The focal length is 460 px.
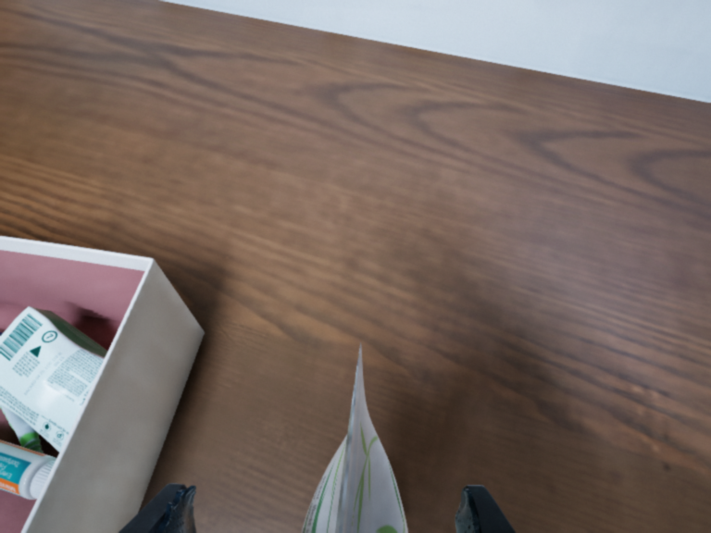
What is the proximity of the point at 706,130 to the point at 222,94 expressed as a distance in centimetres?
45.5

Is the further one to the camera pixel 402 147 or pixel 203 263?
pixel 402 147

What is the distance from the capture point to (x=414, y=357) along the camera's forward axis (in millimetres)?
303

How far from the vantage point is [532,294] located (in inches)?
12.88

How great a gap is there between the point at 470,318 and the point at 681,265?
6.59 inches

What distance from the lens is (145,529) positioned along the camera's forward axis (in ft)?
0.251

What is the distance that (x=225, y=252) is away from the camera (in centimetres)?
35.1

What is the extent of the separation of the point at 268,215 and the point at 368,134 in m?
0.125

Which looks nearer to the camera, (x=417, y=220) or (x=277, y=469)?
(x=277, y=469)

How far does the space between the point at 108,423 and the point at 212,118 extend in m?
0.307

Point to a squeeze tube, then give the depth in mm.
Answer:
(360,483), 87 mm

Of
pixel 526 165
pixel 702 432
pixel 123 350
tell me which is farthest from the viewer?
pixel 526 165

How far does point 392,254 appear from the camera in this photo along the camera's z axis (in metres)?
0.347

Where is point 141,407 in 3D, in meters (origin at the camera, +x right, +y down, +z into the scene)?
(-0.114, 0.075, 0.242)

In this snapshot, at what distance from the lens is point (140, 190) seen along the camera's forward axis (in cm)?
38.6

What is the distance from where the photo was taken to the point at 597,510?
9.98 inches

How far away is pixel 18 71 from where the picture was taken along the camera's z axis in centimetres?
47.8

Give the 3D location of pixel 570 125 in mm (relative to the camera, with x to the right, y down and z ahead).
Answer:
(199, -130, 422)
